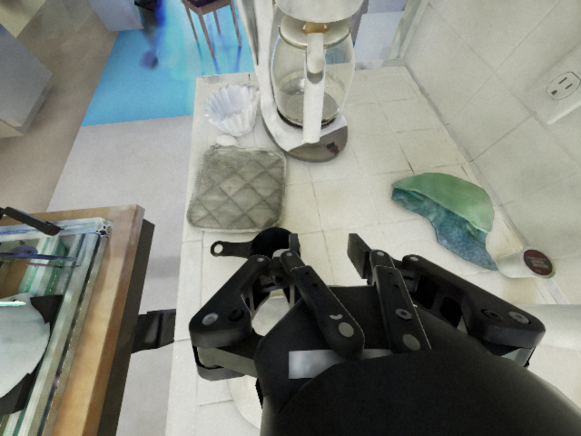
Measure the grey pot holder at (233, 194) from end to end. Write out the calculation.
True size ≈ 18.7 cm
Opposite edges: (194, 184), (283, 196)
Apparent size = sqrt((283 - 194)^2 + (196 - 184)^2) = 90 px
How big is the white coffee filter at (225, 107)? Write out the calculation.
True size ≈ 11.6 cm
Opposite edges: (205, 104), (255, 112)
Apparent size = sqrt((255 - 205)^2 + (112 - 104)^2) = 51 px
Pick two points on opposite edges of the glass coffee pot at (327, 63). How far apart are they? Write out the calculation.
True size ≈ 14.0 cm
Opposite edges: (271, 77), (352, 81)
Apparent size = sqrt((352 - 271)^2 + (81 - 77)^2) = 81 px
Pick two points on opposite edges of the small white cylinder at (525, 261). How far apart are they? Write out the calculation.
True size ≈ 4.6 cm
Opposite edges: (525, 276), (527, 247)
Apparent size = sqrt((527 - 525)^2 + (276 - 247)^2) = 29 px
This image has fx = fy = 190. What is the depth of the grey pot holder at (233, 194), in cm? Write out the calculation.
Depth = focal length * true size / apparent size = 190 * 18.7 / 90 = 39.5 cm
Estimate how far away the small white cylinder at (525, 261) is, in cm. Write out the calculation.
Depth = focal length * true size / apparent size = 190 * 4.6 / 29 = 30.1 cm
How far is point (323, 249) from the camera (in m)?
0.344
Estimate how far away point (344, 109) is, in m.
0.490
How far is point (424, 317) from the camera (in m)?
0.078
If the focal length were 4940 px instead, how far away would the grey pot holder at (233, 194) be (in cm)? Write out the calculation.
Depth = focal length * true size / apparent size = 4940 * 18.7 / 90 = 1026.4 cm
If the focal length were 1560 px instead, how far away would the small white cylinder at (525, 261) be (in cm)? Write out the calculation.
Depth = focal length * true size / apparent size = 1560 * 4.6 / 29 = 247.4 cm
